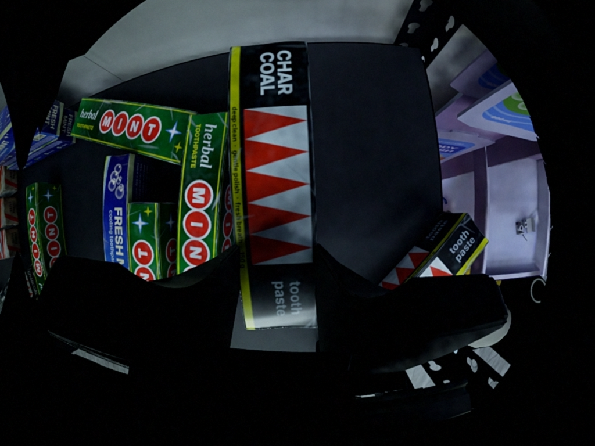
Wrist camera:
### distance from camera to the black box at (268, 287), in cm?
It's about 14.0 cm away.

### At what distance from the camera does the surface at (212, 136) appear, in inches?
Around 7.4 in.

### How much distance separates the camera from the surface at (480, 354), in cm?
Depth: 89.6 cm.

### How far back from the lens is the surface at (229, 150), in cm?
The camera is 12.9 cm from the surface at (229, 150).

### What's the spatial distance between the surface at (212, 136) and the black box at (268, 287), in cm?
It comes to 12.6 cm.

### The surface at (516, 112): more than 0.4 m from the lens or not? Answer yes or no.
No

